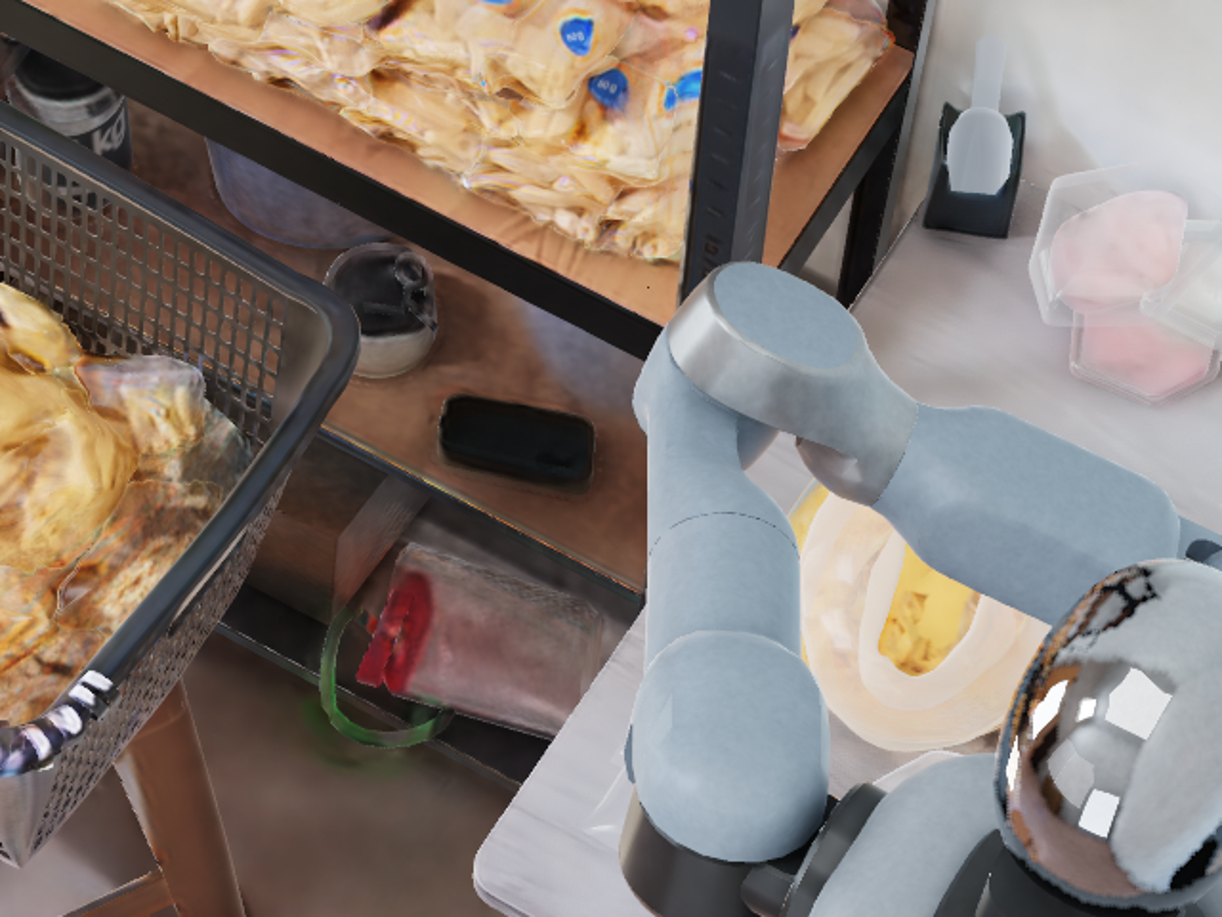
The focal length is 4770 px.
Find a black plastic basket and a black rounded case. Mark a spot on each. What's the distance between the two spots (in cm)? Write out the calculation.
Black plastic basket: pixel (39, 795), depth ≈ 323.4 cm
Black rounded case: pixel (529, 428), depth ≈ 354.7 cm
Gap in the image plane ≈ 41.2 cm
Depth gap = 354.7 − 323.4 = 31.3 cm
Straight-line distance = √(gap in the image plane² + depth gap²) = √(41.2² + 31.3²) = 51.7 cm
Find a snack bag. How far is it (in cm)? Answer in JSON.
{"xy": [447, 104], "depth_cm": 320.5}
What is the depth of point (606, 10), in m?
3.184
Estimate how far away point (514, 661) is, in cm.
383.7
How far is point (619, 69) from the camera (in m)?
3.192
